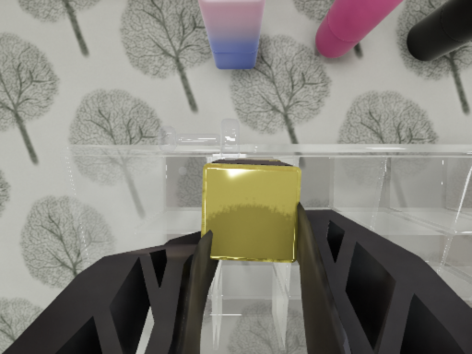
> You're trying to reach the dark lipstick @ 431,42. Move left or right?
Right.
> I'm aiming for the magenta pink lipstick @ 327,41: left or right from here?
Going by the photo, right.
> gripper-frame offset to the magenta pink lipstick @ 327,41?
Measured from the fingertips in the gripper's own frame, the magenta pink lipstick @ 327,41 lies 0.038 m to the right, 0.032 m up and 0.081 m forward.
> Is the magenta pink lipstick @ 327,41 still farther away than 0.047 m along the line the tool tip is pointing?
Yes
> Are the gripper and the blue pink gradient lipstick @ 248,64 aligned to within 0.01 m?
No
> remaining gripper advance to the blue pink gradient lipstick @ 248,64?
0.089 m in the pointing direction.
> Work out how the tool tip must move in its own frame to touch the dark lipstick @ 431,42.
The gripper should go 0.085 m to the right, 0.031 m up and 0.084 m forward.
